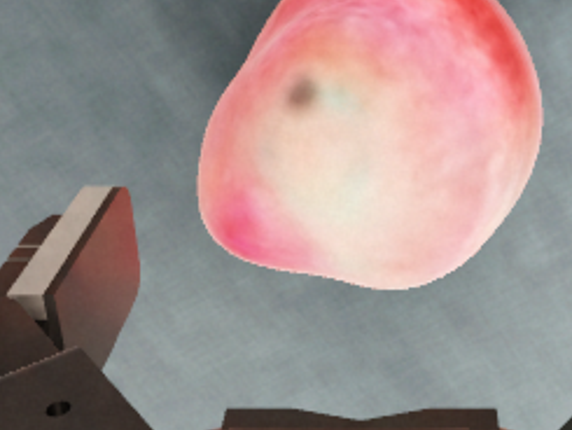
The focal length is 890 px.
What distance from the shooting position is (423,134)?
17.5cm

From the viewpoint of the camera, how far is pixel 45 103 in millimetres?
261

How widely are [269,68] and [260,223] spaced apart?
0.110ft

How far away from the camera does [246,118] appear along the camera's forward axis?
185mm

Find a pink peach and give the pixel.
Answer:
(393, 94)

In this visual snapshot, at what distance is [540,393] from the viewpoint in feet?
0.95

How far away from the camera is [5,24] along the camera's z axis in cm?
25.1

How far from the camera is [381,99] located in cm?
17.2

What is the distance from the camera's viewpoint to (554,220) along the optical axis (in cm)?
26.0

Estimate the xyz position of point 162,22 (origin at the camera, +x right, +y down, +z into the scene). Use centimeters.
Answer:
(-3.3, -5.2, 24.6)

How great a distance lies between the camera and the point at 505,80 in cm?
19.1

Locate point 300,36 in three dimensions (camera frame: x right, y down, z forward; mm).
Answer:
(3, -36, 181)
